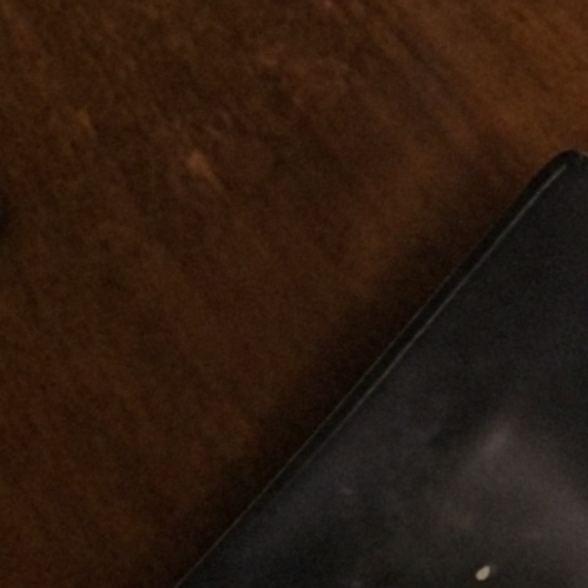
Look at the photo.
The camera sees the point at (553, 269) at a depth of 11.9 cm.
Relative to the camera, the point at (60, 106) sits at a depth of 16.6 cm.
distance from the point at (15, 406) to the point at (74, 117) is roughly 7.6 cm
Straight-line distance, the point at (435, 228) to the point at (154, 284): 6.7 cm.
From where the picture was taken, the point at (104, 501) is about 15.1 cm away.
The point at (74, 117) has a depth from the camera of 16.5 cm.
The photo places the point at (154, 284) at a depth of 15.6 cm.
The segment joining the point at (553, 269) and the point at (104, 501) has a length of 11.4 cm.
